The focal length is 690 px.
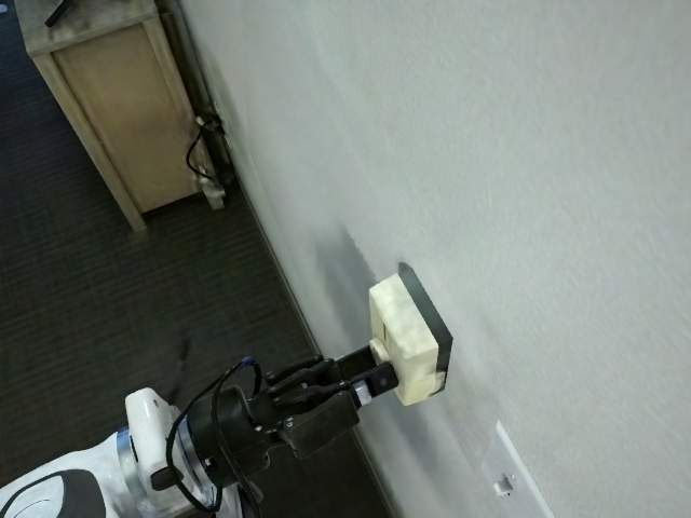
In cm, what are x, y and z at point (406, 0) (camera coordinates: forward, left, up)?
(36.9, -3.2, 13.8)

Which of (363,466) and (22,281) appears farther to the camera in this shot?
(22,281)

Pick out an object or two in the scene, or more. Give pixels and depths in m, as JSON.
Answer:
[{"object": "thermostat", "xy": [411, 352], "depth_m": 0.533}]

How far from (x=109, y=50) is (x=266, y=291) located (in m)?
0.784

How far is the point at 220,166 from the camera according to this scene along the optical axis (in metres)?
2.124

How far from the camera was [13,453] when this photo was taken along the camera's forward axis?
1.829m

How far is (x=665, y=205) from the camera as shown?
9.09 inches

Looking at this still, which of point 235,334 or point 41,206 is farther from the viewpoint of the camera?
point 41,206

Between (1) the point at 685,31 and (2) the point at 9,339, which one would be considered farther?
(2) the point at 9,339

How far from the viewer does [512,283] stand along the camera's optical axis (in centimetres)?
38.2

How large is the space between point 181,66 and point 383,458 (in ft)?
3.590

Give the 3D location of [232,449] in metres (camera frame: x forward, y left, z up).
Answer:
(0.549, 0.090, -0.151)

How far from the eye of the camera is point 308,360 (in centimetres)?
64.3

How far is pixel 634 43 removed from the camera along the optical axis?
215 millimetres

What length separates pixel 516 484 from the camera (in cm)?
51.1

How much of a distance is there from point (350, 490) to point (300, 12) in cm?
138.4

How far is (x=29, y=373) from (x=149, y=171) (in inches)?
26.12

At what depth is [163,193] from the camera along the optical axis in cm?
210.6
